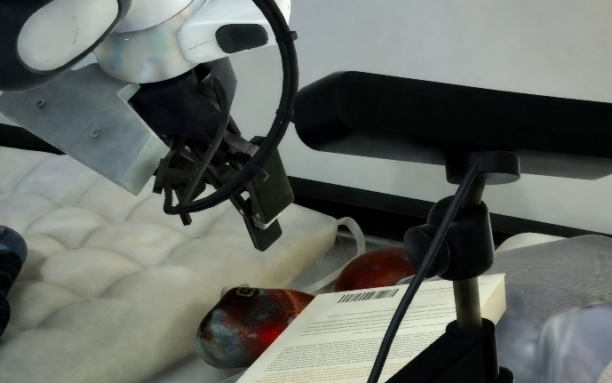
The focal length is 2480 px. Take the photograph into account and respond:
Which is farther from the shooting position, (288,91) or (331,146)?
(288,91)

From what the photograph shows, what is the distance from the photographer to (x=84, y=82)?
1576mm

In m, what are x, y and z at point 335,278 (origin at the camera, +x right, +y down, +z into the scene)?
(0.023, 0.068, 1.937)

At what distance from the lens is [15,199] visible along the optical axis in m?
2.051

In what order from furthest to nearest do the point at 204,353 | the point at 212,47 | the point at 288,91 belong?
the point at 204,353 > the point at 212,47 > the point at 288,91

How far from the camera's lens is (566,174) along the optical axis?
1.130m

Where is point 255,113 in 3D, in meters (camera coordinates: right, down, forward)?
(-0.041, -0.063, 2.009)

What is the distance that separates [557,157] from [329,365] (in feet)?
1.510

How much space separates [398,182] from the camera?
1941mm

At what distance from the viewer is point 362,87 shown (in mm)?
1042

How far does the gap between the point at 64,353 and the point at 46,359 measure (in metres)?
0.017

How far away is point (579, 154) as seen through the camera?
1104mm

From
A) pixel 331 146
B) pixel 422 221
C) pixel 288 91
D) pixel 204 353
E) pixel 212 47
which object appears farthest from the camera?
pixel 422 221

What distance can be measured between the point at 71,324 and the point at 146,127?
32.9 centimetres

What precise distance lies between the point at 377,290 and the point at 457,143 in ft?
2.024

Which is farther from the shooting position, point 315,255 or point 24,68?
point 315,255

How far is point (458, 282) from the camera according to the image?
3.644 ft

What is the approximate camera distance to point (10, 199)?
2051mm

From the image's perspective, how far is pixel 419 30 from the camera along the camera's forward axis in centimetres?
186.9

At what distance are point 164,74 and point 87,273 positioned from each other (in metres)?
0.377

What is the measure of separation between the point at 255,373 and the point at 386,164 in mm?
425

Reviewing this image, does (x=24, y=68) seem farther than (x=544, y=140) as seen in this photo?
Yes

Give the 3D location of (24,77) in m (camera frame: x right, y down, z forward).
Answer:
(-0.167, -0.068, 1.472)
